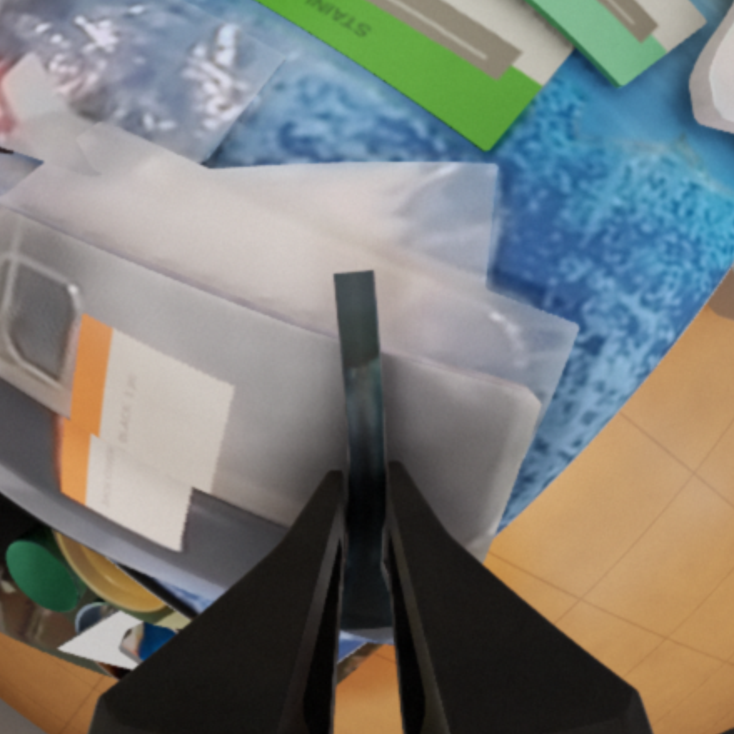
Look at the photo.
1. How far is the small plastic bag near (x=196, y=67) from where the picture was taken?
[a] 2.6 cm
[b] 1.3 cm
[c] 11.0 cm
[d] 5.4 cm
c
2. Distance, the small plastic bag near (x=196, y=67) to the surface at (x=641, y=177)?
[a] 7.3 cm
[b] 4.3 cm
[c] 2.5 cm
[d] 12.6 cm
d
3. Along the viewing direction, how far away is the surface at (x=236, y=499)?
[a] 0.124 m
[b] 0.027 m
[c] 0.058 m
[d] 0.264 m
a
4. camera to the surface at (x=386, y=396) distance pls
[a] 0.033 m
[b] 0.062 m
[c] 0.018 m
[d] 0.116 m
d
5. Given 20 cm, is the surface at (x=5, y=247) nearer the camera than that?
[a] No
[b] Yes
b
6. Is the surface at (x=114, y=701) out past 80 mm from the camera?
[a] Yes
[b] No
b
